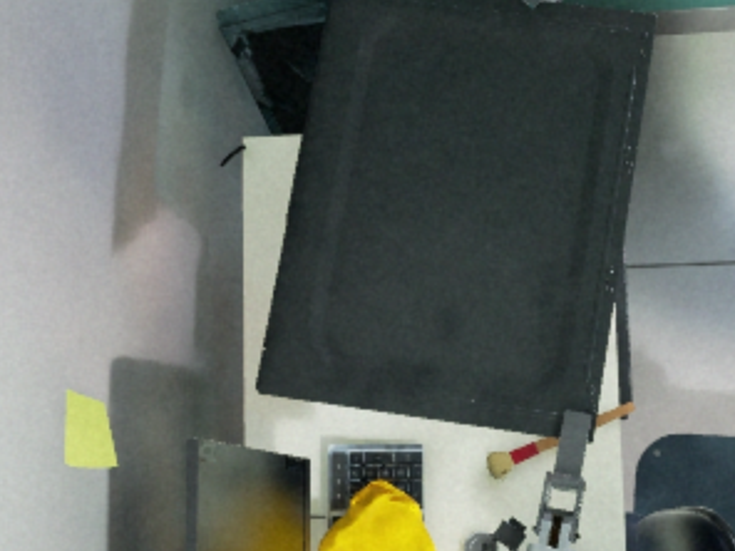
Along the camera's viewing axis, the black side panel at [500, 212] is 111.8cm out.
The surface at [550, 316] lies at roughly 108.6cm from the camera.
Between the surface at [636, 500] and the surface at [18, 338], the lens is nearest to the surface at [18, 338].
